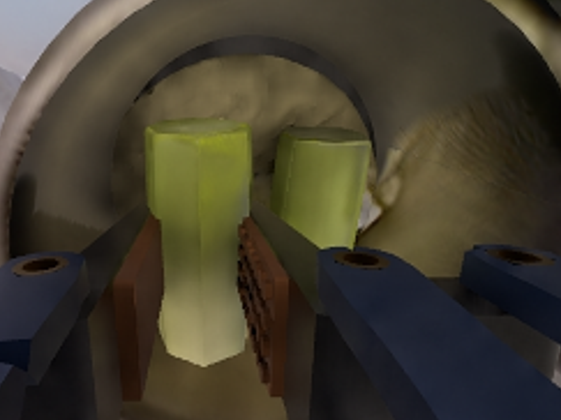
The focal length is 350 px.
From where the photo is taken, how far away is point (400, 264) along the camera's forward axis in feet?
0.14

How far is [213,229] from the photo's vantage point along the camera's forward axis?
0.262ft

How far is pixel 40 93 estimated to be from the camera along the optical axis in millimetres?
52

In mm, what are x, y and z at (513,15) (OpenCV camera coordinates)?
(34, -31, 69)

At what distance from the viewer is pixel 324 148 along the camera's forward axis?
10.7 cm

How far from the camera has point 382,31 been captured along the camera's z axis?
0.09 metres

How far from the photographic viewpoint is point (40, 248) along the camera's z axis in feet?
0.23

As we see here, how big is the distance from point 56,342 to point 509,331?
46 millimetres

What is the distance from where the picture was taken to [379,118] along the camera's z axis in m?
0.14

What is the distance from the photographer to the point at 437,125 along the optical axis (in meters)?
0.11

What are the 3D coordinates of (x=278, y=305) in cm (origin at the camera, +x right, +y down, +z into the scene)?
(-0.2, 1.4, 5.1)

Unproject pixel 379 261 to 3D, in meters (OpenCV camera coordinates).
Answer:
(0.010, 0.006, 0.044)

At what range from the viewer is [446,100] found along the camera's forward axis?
0.10m
